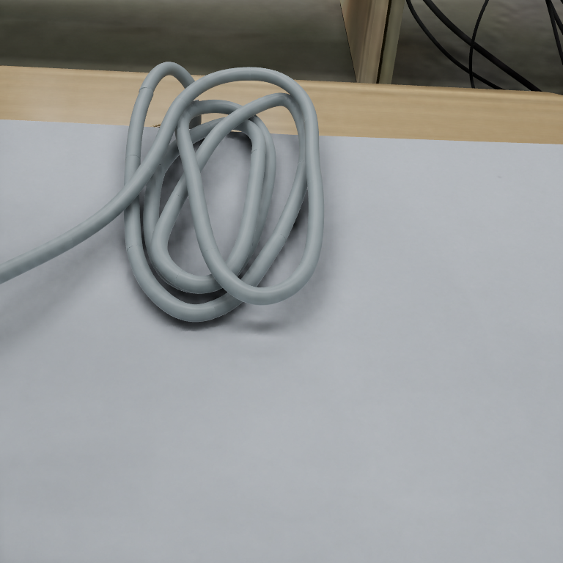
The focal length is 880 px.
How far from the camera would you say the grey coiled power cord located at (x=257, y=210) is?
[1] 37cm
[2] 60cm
1
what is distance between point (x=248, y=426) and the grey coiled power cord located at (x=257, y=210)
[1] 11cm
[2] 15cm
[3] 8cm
1
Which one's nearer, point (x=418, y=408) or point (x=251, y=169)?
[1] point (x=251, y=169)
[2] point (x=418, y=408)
2
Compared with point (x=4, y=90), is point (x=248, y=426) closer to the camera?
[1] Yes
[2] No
1
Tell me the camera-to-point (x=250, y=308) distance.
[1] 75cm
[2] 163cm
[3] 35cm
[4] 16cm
3
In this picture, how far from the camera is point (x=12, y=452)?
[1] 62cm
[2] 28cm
2
